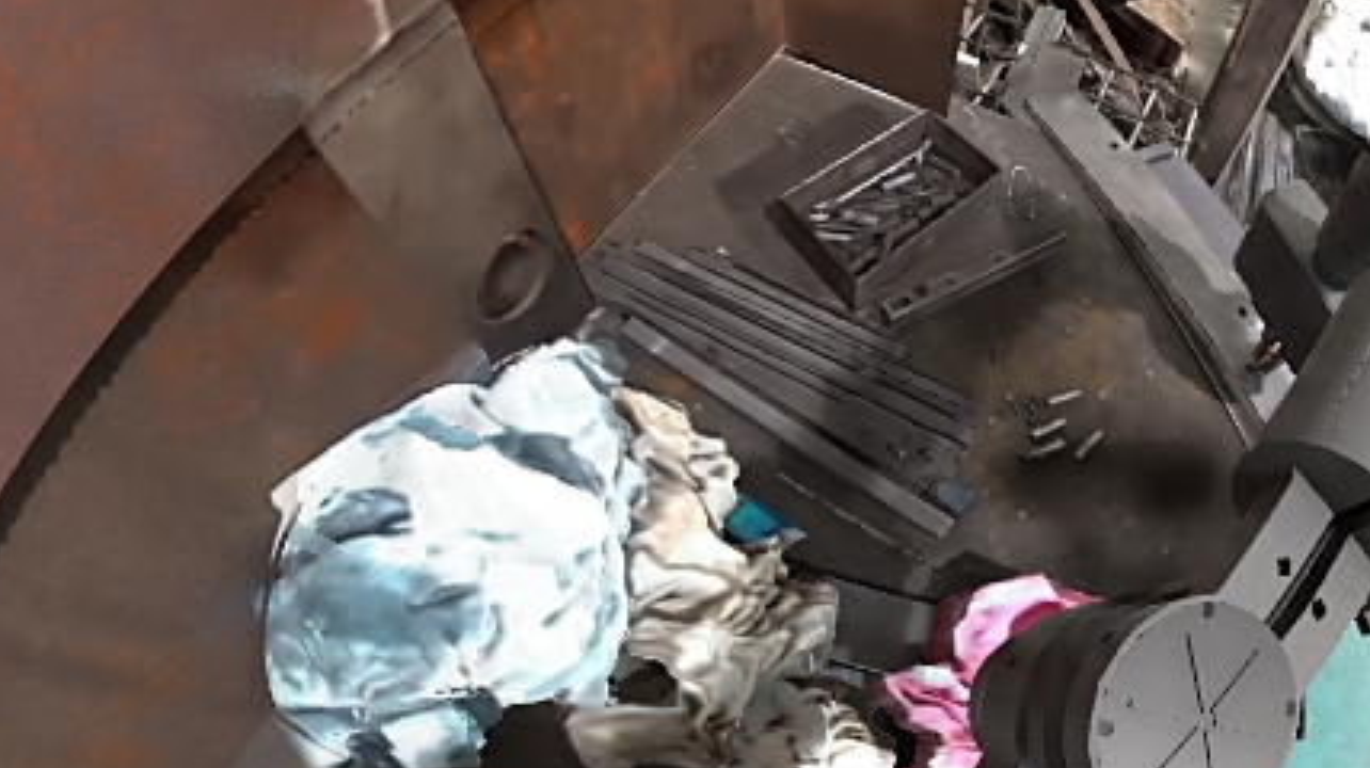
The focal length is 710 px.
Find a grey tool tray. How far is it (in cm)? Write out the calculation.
Position in the image: (814, 257)
Edges: (853, 153), (931, 250)
Size in pixels = √((931 - 853)² + (250 - 153)²) = 124 px
Actual size ≈ 10.6 cm
Distance = focal length · actual size / size in pixels = 710 · 10.6 / 124 = 60.7 cm
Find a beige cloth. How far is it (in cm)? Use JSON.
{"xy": [734, 760], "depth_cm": 36.2}
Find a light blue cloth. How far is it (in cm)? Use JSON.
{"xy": [382, 584], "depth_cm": 39.3}
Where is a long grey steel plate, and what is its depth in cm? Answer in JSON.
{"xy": [1217, 318], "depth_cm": 50.2}
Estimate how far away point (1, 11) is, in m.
0.123
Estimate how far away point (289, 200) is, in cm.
29.1
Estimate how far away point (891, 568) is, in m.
0.451
